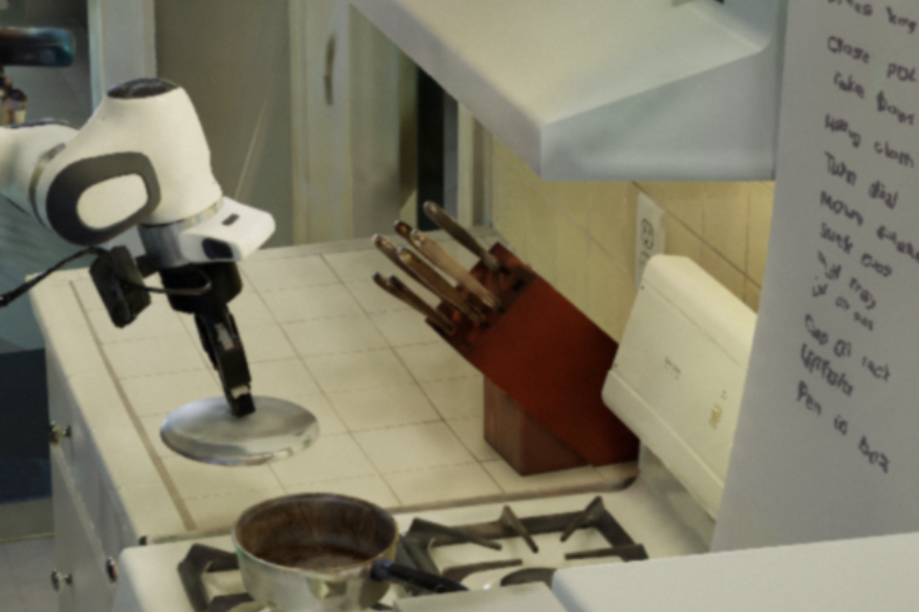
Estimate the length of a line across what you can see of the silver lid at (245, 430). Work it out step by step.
True size: about 15.8 cm
Opposite edges: (160, 434), (318, 427)
Size in pixels = sqrt((318 - 160)^2 + (434 - 427)^2) = 158 px
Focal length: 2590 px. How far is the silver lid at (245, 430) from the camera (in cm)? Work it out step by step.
Distance = focal length * true size / size in pixels = 2590 * 15.8 / 158 = 259.0 cm
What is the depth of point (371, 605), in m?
2.44
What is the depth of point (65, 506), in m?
3.32
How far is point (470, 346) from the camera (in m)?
2.67
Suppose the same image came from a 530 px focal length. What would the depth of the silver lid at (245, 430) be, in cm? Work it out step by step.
Distance = focal length * true size / size in pixels = 530 * 15.8 / 158 = 53.0 cm
